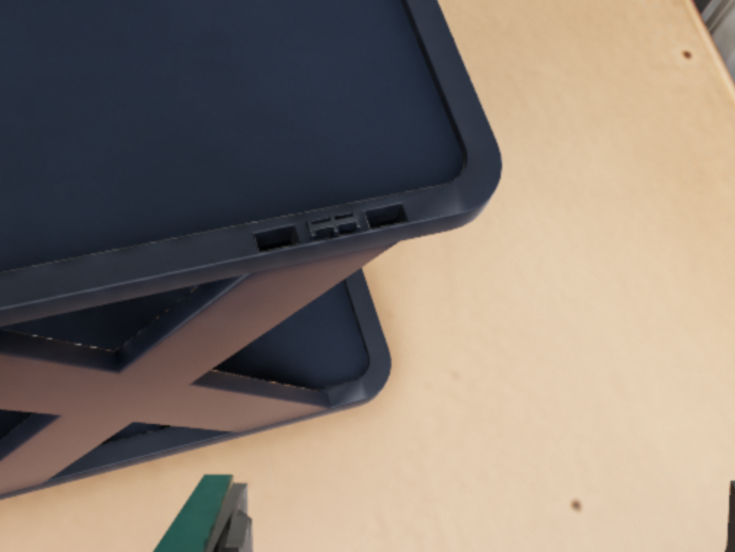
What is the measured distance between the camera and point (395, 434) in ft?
1.22

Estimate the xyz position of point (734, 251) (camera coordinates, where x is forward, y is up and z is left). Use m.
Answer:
(0.438, 0.012, -0.180)

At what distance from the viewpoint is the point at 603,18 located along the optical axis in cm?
48.9

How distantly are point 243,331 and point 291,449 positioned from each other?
0.408 ft

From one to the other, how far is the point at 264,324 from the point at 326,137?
0.06 meters

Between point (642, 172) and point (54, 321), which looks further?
point (642, 172)

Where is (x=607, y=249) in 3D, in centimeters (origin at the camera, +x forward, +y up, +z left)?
(42.7, 1.3, -11.5)

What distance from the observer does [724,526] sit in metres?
0.38

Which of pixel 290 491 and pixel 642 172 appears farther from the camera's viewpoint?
pixel 642 172

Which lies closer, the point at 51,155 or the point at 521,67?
the point at 51,155

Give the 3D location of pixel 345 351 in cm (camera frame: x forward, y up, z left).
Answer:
(37.8, -3.2, 0.9)

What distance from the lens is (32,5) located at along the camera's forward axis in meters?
0.23

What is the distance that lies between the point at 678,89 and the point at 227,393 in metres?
0.31

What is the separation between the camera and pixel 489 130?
0.770 ft

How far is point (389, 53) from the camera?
24.4 centimetres

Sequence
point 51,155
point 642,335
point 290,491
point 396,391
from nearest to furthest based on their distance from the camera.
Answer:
point 51,155
point 290,491
point 396,391
point 642,335

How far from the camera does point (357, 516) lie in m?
0.36

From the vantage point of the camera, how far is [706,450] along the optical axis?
0.39m

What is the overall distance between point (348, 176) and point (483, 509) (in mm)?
192

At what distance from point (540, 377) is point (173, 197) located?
0.23 meters

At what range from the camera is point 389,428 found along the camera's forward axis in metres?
0.37

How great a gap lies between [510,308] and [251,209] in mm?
212

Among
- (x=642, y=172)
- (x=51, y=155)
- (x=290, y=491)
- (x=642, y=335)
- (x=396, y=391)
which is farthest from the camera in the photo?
(x=642, y=172)
